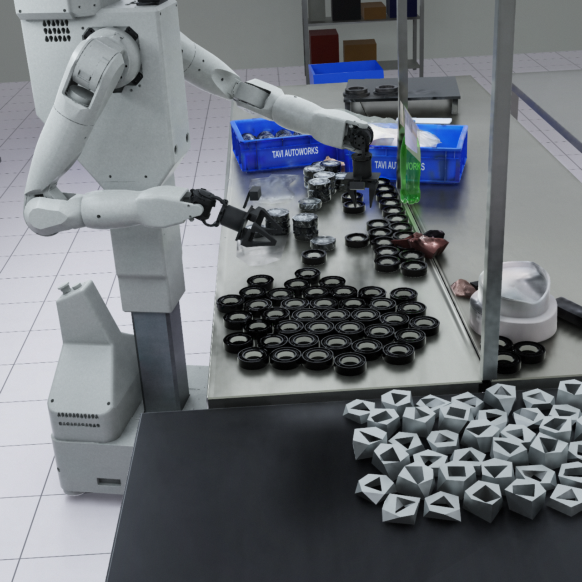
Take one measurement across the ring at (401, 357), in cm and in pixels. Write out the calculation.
Physical span ≈ 7.2 cm
Opposite edges: (382, 353), (414, 353)
Span in the image = 414 - 382 = 32 px
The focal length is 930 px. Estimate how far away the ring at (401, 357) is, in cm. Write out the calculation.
Distance = focal length · physical span / span in the image = 930 · 7.2 / 32 = 209.2 cm
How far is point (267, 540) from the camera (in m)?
1.604
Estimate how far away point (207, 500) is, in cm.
171.3
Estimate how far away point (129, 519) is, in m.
1.674
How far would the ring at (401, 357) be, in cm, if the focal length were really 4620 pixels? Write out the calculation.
Distance = focal length · physical span / span in the image = 4620 · 7.2 / 32 = 1039.5 cm
